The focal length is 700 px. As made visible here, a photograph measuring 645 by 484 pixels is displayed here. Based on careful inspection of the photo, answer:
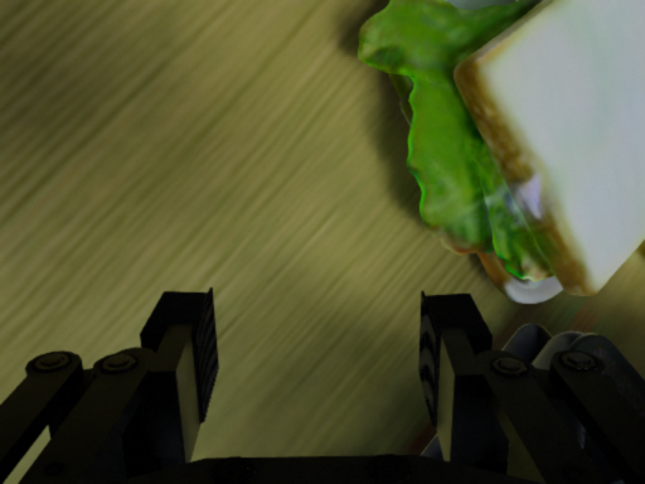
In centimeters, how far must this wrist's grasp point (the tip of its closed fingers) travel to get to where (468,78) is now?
14.6

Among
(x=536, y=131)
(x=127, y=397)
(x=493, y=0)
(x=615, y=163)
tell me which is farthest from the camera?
(x=493, y=0)

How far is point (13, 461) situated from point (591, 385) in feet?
0.246

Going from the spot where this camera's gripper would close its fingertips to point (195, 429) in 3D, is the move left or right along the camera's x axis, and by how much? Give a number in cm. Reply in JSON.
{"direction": "left", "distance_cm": 2.0}

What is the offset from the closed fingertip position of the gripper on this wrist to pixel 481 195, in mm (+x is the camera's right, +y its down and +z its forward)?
(62, -33, 137)

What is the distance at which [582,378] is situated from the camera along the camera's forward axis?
0.097 metres

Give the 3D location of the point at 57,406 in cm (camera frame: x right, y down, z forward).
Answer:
(-3.6, 2.2, 9.5)

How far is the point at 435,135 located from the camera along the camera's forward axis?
25.4 centimetres

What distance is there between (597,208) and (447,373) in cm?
19.4

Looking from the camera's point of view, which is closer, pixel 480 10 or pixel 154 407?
pixel 154 407

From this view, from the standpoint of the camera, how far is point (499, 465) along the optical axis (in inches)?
4.07

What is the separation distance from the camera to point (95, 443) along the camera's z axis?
84mm

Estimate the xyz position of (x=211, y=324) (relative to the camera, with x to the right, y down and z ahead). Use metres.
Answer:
(-0.020, 0.015, 0.125)

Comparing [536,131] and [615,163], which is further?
[615,163]

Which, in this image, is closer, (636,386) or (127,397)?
(127,397)

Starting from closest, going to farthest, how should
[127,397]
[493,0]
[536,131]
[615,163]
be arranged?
1. [127,397]
2. [536,131]
3. [615,163]
4. [493,0]

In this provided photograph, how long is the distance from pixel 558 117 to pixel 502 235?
49mm

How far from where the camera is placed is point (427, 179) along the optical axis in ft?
0.841

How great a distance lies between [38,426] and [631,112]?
26.2cm

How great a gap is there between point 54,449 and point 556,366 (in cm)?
6.8

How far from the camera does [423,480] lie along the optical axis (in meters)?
0.072

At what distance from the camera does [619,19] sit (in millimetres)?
277

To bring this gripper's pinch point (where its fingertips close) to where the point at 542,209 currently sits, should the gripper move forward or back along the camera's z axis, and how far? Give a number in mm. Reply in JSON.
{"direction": "forward", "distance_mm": 128}

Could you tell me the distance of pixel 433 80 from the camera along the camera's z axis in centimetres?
25.8

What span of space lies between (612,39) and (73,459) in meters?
0.265

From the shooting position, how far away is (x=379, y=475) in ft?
0.238

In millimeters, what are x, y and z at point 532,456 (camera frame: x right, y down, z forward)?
(25, 25, 82)
